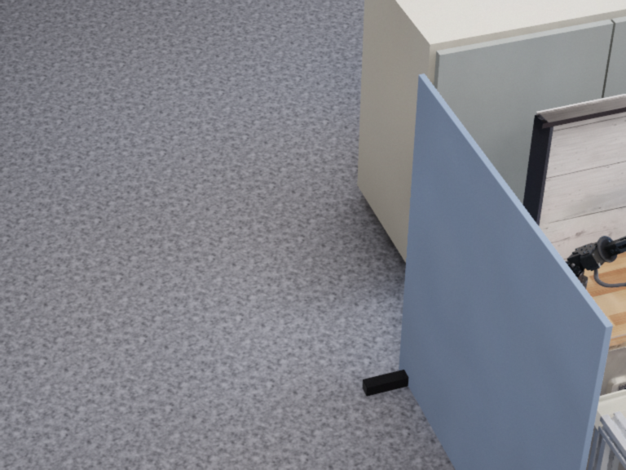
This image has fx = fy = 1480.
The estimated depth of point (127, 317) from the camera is 12.1 feet.
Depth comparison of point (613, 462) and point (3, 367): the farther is point (3, 367).
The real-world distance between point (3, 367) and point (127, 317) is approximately 1.1 feet.
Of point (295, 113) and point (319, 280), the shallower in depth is point (319, 280).
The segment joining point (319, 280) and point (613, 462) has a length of 4.0 feet.
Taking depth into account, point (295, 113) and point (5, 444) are 4.9 feet apart.
